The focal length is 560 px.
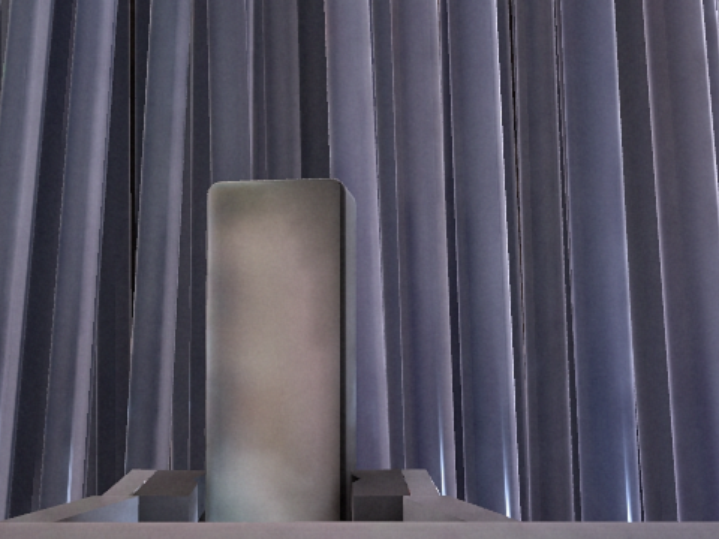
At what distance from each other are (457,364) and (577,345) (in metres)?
0.037

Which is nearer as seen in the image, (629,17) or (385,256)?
(629,17)

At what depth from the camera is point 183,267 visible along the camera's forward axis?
16.5 cm

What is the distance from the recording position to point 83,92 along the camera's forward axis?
0.134 metres

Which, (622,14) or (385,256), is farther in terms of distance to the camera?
(385,256)

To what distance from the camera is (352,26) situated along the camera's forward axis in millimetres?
119

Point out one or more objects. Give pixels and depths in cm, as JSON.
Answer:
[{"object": "flat rectangular bar", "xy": [301, 321], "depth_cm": 10.0}]

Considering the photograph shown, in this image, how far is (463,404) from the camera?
0.115 meters

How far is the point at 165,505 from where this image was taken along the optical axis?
0.295 ft

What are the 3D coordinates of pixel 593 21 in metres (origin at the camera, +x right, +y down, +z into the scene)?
(0.046, -0.049, 0.112)

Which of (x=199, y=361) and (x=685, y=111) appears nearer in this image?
(x=685, y=111)

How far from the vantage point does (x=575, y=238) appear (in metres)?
0.113

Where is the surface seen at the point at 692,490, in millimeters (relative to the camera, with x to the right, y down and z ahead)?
(61, 41, 106)

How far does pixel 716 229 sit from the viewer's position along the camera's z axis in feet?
0.352

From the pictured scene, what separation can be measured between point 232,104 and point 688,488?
12.7cm

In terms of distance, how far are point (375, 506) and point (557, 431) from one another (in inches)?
2.59

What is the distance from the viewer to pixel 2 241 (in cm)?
12.9

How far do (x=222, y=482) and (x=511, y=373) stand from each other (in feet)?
0.195
